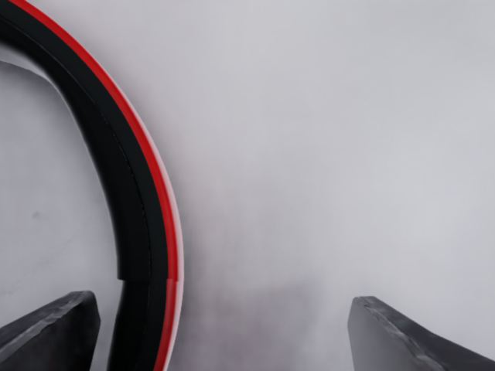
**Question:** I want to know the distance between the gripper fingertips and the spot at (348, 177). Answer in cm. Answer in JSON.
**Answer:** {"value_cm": 5.6}

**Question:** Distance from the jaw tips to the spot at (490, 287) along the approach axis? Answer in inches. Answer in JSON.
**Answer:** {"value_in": 0.7}

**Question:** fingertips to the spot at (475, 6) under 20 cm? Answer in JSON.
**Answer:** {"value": true}

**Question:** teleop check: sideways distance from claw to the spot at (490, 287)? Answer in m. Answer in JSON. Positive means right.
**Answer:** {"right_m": 0.081}

